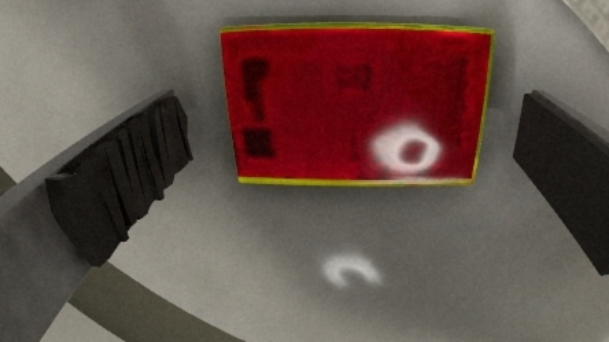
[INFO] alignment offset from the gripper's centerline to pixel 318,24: left by 0.9 cm, up by 2.4 cm
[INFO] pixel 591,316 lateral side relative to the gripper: right
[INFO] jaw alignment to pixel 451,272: right by 4.1 cm, down by 7.1 cm
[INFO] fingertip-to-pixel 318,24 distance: 2.8 cm
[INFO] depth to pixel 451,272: 12.7 cm
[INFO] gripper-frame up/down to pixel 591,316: down by 13.0 cm
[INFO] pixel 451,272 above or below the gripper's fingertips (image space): below
